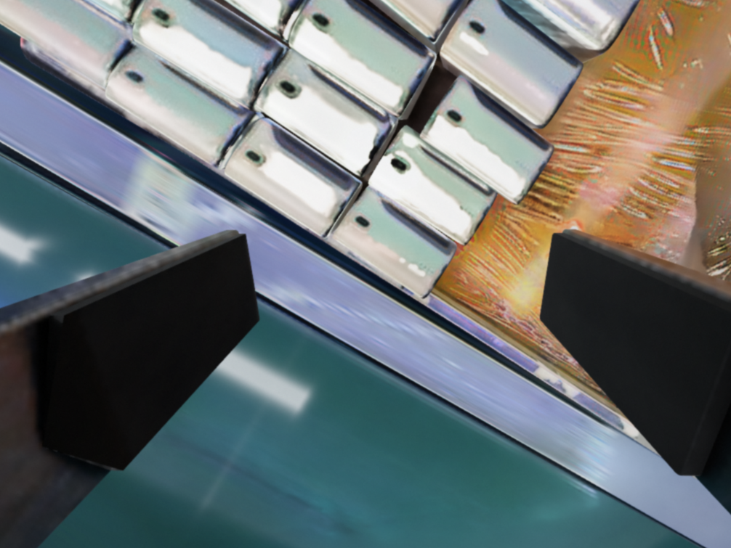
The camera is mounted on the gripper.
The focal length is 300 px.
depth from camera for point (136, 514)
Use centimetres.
about 33.7 centimetres
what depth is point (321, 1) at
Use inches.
about 5.6 inches
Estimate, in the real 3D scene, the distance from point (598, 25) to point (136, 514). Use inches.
about 20.6 inches
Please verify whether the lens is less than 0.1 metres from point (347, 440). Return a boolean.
false
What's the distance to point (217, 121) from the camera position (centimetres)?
about 16.9 centimetres
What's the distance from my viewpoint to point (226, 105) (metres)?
about 0.169 metres
